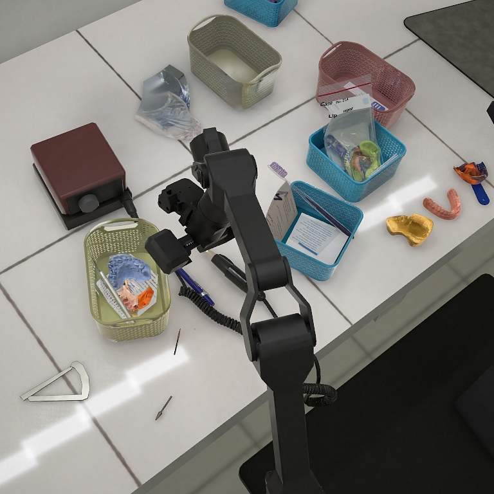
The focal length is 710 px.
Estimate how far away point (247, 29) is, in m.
1.49
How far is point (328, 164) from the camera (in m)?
1.36
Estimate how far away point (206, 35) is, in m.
1.51
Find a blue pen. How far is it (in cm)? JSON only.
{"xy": [197, 287], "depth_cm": 124.9}
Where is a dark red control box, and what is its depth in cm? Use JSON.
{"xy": [71, 179], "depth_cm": 124.8}
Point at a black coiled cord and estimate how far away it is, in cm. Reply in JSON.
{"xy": [217, 316], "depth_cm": 121.8}
